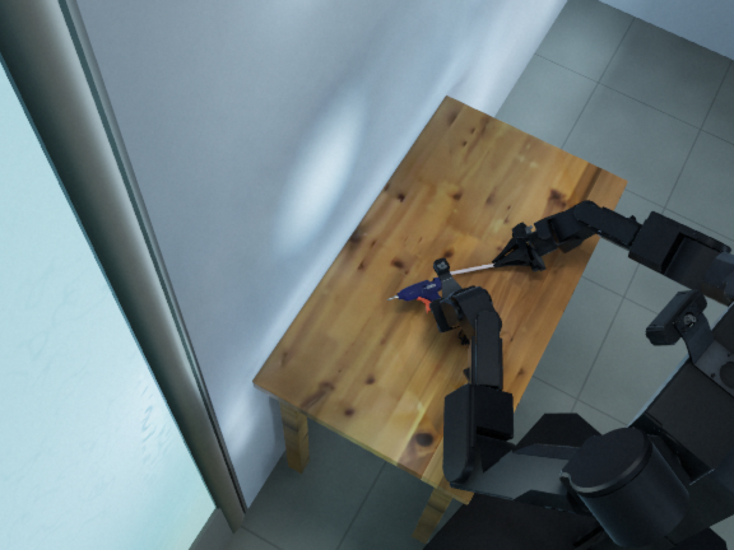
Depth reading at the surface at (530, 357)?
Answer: Looks like 5.8 ft.
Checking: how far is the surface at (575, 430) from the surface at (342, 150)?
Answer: I'd say 3.6 ft.
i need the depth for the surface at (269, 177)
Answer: Somewhere near 4.2 ft.
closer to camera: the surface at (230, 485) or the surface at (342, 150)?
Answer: The surface at (342, 150) is closer to the camera.
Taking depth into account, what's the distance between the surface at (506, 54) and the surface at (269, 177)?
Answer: Around 5.1 ft, point to point.
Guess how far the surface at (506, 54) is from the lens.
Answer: It's 8.6 ft away.
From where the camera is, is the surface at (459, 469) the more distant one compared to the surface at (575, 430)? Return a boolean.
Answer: False
